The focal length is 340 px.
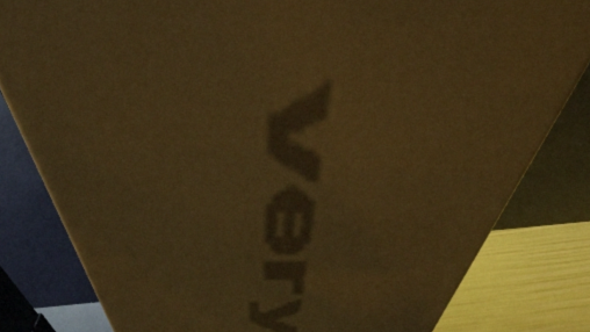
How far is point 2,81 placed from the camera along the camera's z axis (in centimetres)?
2.0

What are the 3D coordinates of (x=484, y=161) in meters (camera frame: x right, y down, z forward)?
(0.014, 0.000, 0.027)

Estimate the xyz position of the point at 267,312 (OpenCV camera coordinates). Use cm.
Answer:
(-0.3, 1.6, 3.8)

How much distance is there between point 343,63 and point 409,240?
0.018 meters

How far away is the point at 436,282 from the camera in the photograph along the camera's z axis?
0.036 metres

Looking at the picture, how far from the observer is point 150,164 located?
0.025m

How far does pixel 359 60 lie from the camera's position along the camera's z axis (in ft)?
0.070

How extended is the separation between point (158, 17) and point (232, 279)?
0.025 metres

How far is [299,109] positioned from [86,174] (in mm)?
17

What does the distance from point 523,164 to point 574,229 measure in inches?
16.48

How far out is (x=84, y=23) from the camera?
1.9 cm

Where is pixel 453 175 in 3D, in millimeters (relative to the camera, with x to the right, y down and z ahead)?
(12, 1, 28)

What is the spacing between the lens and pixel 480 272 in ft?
1.032

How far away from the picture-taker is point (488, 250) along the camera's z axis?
1.095 feet

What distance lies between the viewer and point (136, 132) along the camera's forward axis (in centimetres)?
2.3

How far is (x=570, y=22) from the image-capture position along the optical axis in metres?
0.021

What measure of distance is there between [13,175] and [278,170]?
1.938 meters
